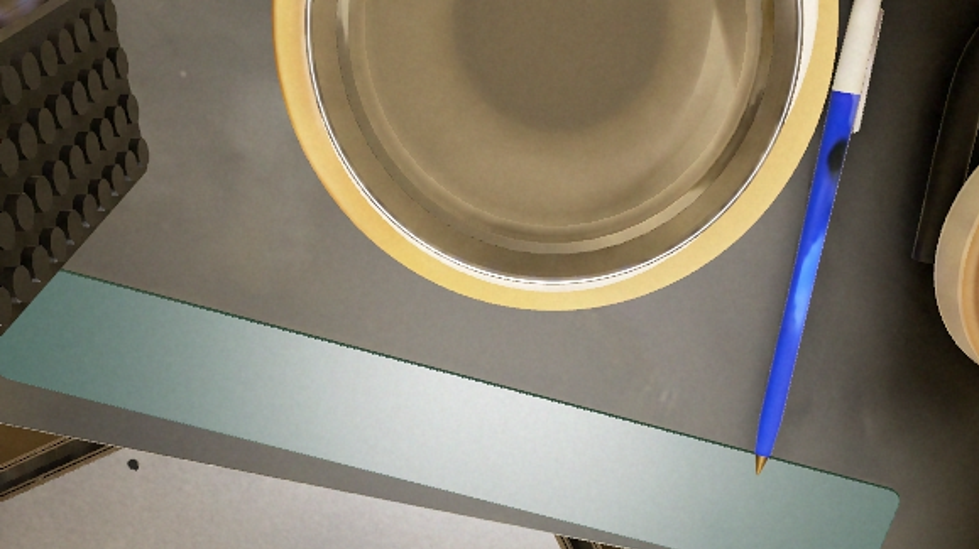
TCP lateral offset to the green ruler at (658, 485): Right 3 centimeters.
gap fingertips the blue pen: 23 centimeters.
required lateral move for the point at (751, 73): Right.
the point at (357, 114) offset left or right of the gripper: Left 3 centimeters.
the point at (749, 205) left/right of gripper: Right.
